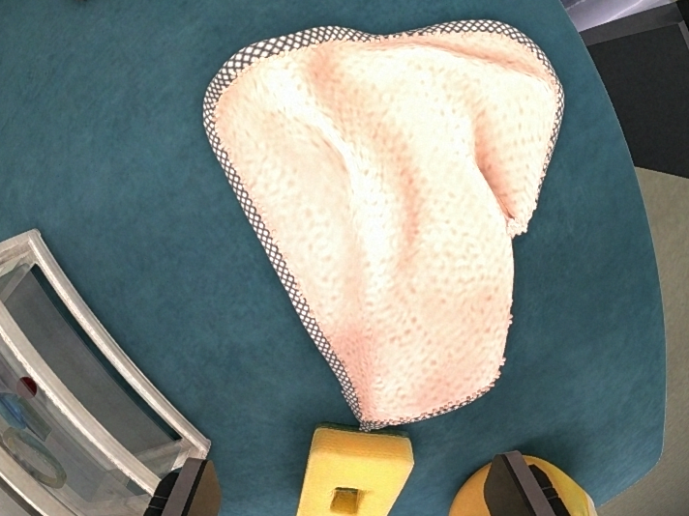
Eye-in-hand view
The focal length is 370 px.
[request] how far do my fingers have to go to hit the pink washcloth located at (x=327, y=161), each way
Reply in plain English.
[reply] You'd move 0.009 meters to the left, 0.091 meters up and 0.082 meters forward.
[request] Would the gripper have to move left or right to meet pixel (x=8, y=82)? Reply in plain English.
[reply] Confirmed: left.
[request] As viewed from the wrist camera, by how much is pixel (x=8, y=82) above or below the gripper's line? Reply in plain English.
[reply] Target offset 0.162 meters up.
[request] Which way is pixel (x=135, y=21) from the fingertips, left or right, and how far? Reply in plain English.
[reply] Estimate: 0.120 meters to the left.
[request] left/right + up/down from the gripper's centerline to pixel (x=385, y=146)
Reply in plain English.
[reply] Jog 0.018 meters to the right and 0.098 meters up.
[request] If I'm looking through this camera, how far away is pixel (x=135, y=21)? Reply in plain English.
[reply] Looks like 0.167 meters.
